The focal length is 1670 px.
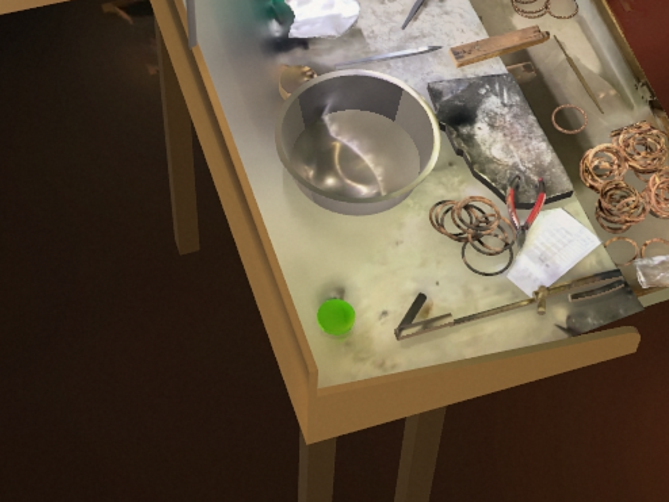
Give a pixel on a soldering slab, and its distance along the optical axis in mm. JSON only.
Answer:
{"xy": [501, 122], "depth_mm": 2496}

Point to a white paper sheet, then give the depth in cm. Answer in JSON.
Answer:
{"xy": [557, 232], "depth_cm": 241.3}

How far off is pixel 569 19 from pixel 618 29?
0.09m

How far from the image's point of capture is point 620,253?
251.2 centimetres

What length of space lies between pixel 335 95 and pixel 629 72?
0.50 m

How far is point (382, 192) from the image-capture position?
8.005 feet

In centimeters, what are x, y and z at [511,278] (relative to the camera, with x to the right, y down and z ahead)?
(25.0, 3.8, 236.7)

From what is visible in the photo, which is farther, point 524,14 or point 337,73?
point 524,14

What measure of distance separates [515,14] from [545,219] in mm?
480

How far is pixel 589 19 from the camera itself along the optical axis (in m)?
2.74

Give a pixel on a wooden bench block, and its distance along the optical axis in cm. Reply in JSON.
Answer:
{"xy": [469, 56], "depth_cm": 257.0}

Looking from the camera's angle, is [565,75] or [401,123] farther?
[565,75]

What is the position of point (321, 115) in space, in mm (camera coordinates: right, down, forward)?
(-19, -201, 2486)

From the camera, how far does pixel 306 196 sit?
2.41 m

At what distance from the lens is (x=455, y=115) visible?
2.50m

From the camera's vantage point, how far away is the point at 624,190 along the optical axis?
2525 mm

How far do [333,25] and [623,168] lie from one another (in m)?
0.50

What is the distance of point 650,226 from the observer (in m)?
2.54

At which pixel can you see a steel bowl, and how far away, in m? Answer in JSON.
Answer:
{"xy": [359, 142], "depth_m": 2.488}

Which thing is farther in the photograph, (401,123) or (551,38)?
(551,38)

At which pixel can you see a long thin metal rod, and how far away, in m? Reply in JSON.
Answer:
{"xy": [436, 324], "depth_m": 2.307}

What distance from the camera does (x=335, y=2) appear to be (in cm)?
261.3
